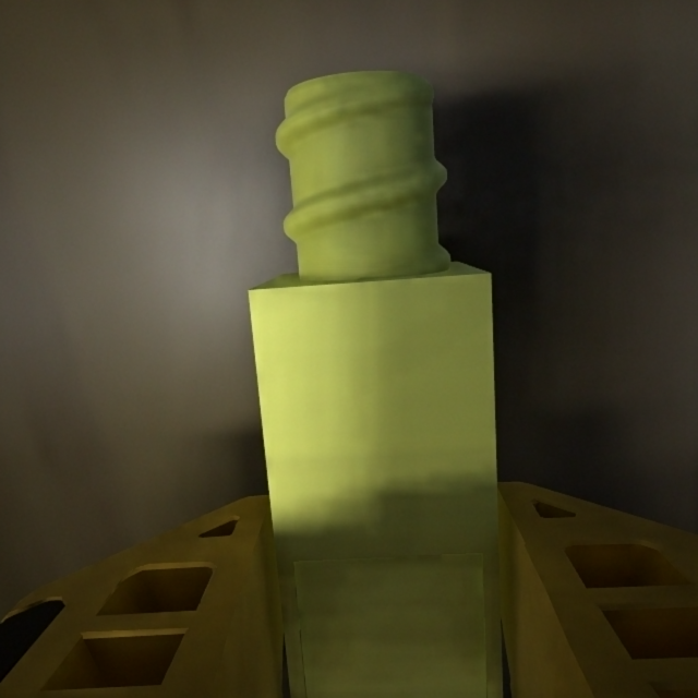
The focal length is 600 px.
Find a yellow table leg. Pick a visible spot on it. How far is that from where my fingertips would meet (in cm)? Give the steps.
Where the fingertips would meet: pixel (384, 506), depth ≈ 9.6 cm
Yellow table leg: pixel (398, 575), depth ≈ 8.1 cm
Ahead = object depth − fingertip depth = 8.1 − 9.6 = -1.5 cm
Right of the fingertips ≈ 0.1 cm
Down from the fingertips ≈ 0.5 cm
Total distance = √(ahead² + right² + down²) = √((-1.5)² + 0.1² + 0.5²) = 1.6 cm
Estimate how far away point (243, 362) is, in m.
0.12
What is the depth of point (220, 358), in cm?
12.3
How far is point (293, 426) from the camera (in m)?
0.08
